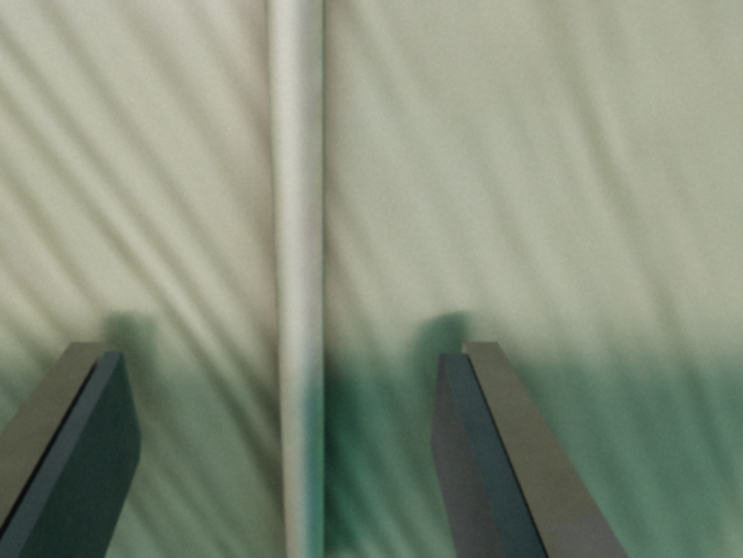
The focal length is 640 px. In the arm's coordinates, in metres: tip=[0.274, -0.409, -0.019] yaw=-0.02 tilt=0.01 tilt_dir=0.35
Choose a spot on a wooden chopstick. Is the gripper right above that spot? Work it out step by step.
Wooden chopstick: at (300, 84)
Going straight down, the gripper lands at: (287, 363)
Gap right in the picture ~ 0.002 m
Gap up in the picture ~ 0.036 m
Picture right, in the arm's axes = (cos(yaw), sin(yaw)) = (cos(-0.02), sin(-0.02)) = (1.000, -0.020)
Picture up, in the arm's axes = (-sin(yaw), cos(yaw)) = (0.020, 1.000)
Move = gap right * picture right + gap up * picture up = 0.002 * (1.000, -0.020) + 0.036 * (0.020, 1.000) = (0.003, 0.036) m
Target = tip + move = (0.274, -0.409) + (0.003, 0.036) = (0.277, -0.373) m
Distance to move = sqrt(0.003**2 + 0.036**2) = 0.036 m
Lined up (within 0.02 m)? 0.036 >= 0.02, so no
